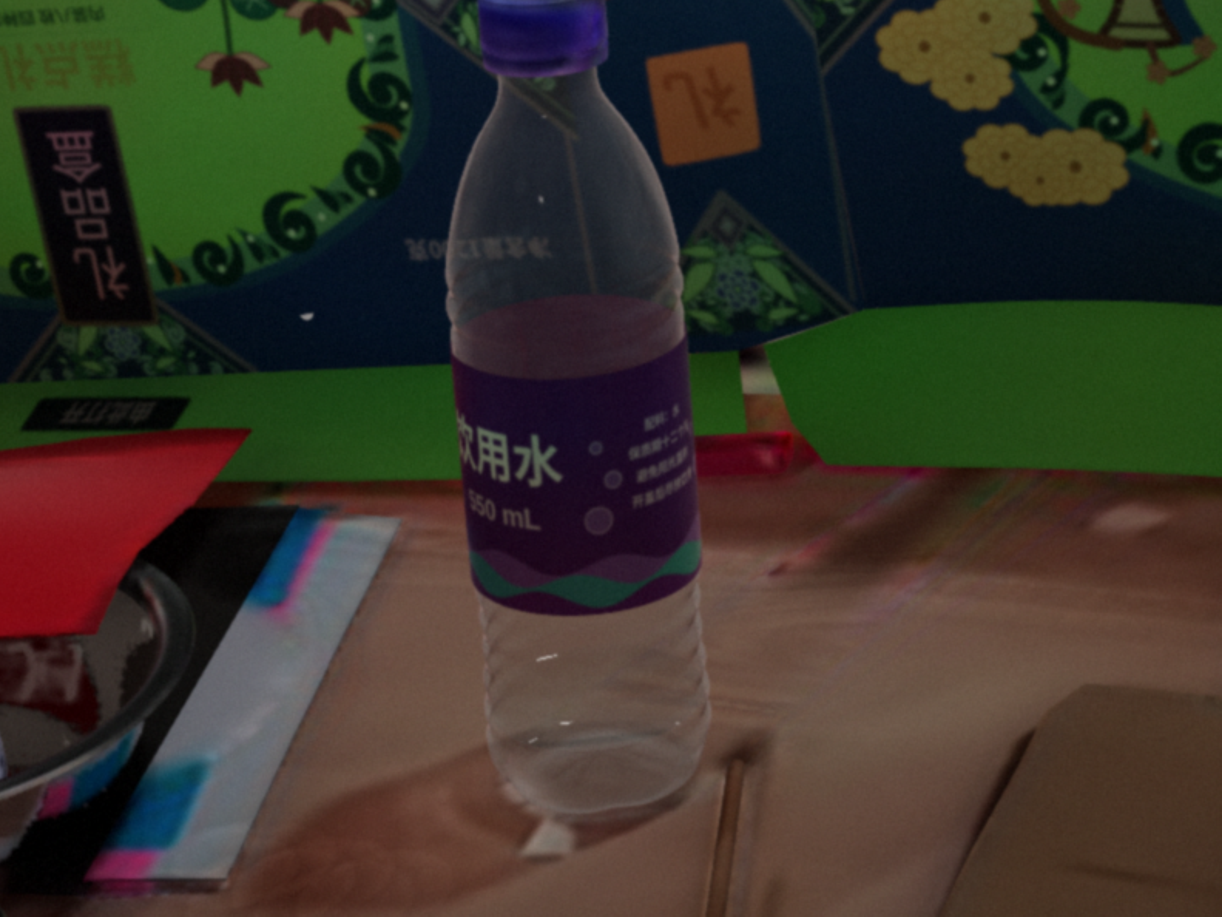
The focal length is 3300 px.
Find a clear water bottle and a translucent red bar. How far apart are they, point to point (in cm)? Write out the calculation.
Clear water bottle: at (526, 351), depth ≈ 84.8 cm
Translucent red bar: at (778, 446), depth ≈ 107.0 cm
Difference in the image plane ≈ 9.9 cm
Depth difference = 107.0 - 84.8 = 22.2 cm
Total distance = √(difference in the image plane² + depth difference²) = √(9.9² + 22.2²) = 24.3 cm
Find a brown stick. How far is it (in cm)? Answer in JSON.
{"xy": [735, 788], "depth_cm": 89.0}
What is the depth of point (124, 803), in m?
0.92
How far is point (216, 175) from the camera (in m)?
1.14
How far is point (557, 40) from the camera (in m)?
0.84
